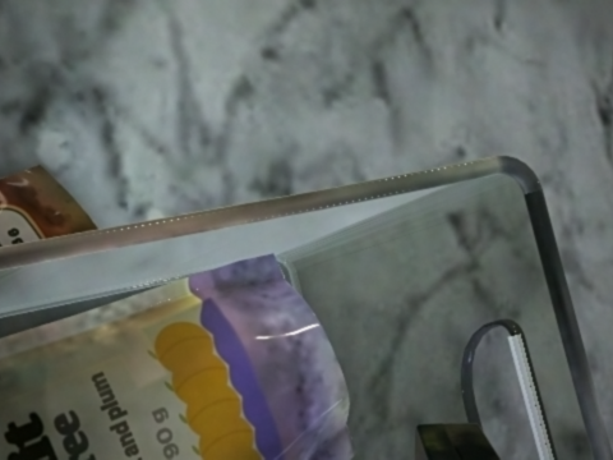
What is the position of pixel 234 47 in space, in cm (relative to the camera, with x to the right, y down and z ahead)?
(-2.4, -6.1, 30.2)

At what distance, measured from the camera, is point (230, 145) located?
0.30 metres

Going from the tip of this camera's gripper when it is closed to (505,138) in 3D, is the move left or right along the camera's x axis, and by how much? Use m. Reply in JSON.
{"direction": "right", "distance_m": 0.049}

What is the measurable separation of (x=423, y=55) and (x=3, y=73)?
149 millimetres

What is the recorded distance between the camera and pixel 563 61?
1.169ft

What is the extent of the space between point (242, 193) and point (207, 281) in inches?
1.57

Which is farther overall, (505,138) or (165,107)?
(505,138)

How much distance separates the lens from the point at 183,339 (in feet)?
0.82

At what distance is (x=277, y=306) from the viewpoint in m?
0.26

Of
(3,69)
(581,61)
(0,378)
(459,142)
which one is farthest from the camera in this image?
(581,61)

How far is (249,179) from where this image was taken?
29.6cm

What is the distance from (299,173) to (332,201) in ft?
0.47

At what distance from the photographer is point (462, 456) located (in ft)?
0.49

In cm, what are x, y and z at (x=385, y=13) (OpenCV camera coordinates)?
(2.8, -7.9, 32.7)

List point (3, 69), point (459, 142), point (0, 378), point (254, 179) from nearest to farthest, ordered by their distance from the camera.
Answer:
1. point (0, 378)
2. point (3, 69)
3. point (254, 179)
4. point (459, 142)

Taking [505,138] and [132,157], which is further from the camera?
[505,138]

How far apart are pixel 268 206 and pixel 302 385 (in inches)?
4.32

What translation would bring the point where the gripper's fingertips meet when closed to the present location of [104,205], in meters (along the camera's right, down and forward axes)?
(-0.088, -0.053, 0.110)

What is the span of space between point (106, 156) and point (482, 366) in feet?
0.49

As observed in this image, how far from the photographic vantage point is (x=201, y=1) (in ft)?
0.98

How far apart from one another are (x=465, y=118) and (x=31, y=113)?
0.512ft

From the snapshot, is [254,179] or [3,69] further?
[254,179]

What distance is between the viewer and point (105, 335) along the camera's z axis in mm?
250

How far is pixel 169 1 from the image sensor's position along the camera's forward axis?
0.967 feet

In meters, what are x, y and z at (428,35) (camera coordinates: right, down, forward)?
(0.045, -0.072, 0.333)

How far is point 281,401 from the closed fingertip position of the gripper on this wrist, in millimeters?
94
